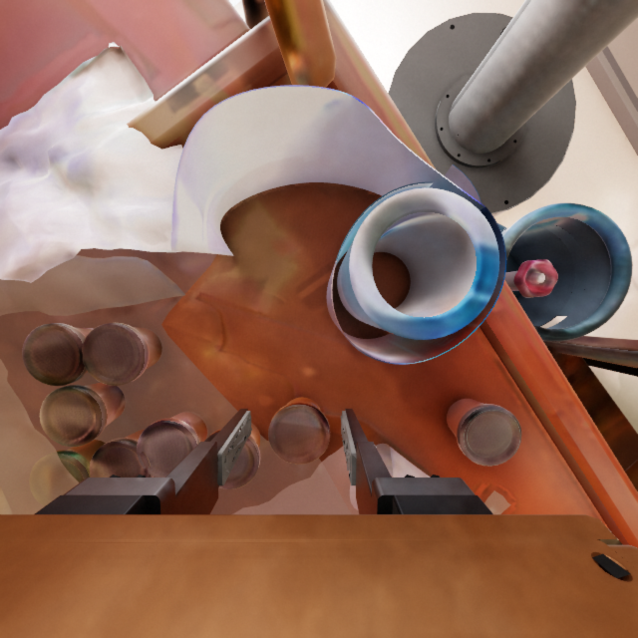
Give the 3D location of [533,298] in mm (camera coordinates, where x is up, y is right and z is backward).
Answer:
(40, 421, -424)

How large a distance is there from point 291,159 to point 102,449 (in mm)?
223

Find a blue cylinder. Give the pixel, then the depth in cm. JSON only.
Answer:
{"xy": [427, 219], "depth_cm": 9.9}

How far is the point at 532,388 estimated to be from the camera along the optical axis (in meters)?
0.16

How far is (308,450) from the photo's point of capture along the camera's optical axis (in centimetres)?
14.4

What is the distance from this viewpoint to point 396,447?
170 mm

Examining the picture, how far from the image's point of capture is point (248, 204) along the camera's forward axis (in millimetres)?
158

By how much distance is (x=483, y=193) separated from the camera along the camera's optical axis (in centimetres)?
62.4

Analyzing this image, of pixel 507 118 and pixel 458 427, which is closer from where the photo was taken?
pixel 458 427

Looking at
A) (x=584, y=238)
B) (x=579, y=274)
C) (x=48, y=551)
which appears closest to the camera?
(x=48, y=551)

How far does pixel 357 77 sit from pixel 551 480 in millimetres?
330

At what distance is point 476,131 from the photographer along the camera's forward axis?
1.814 ft

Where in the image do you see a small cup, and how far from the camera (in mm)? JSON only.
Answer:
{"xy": [311, 429], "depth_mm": 143}

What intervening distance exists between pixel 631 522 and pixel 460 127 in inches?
31.22

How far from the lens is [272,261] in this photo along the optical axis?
16.1 centimetres

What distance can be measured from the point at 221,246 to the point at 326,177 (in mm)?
86

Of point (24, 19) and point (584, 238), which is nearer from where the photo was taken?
point (24, 19)

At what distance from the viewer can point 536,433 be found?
0.552ft

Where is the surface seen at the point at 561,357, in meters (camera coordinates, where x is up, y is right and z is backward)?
(-0.100, 0.635, -0.566)
